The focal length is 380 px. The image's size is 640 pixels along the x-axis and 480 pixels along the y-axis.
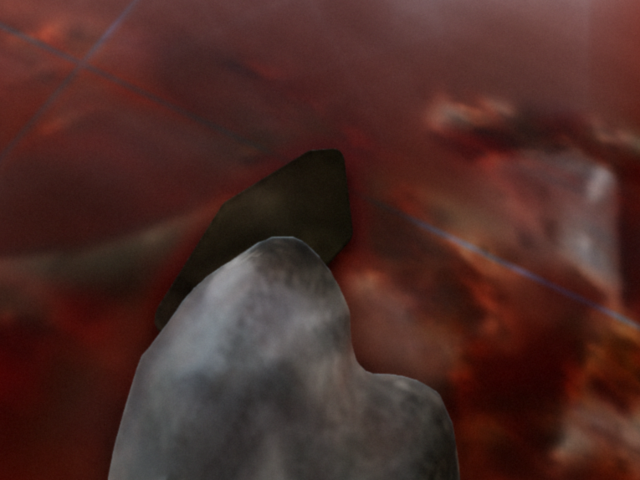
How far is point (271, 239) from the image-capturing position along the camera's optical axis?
13.2 cm

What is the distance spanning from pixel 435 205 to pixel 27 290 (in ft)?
0.579

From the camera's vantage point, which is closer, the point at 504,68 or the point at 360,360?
the point at 360,360

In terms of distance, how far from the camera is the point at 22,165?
14.2 centimetres

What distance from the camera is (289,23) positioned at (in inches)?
8.05

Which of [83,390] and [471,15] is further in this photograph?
[471,15]

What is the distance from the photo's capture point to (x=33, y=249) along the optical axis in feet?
0.438

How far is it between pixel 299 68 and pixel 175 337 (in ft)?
0.493

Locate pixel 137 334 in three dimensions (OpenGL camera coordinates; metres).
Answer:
(-0.068, -0.035, -0.135)

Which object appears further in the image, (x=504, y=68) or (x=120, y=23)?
(x=504, y=68)

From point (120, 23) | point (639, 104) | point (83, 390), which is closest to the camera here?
point (83, 390)

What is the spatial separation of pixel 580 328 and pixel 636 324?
0.032 m

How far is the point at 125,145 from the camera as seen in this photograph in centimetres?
15.7

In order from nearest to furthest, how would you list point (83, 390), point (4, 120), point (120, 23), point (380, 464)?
point (380, 464), point (83, 390), point (4, 120), point (120, 23)

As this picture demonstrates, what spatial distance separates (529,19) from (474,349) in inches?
8.52

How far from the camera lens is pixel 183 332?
107 mm

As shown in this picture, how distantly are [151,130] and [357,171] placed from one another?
9.6 centimetres

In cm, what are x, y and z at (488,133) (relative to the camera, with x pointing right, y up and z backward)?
(8.9, 5.7, -21.7)

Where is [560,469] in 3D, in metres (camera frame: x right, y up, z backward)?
(0.094, -0.091, -0.166)

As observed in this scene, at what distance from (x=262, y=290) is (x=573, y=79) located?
0.805 feet

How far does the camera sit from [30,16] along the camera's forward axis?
0.536 feet

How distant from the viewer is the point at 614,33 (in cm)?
27.8

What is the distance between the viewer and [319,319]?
0.118 metres
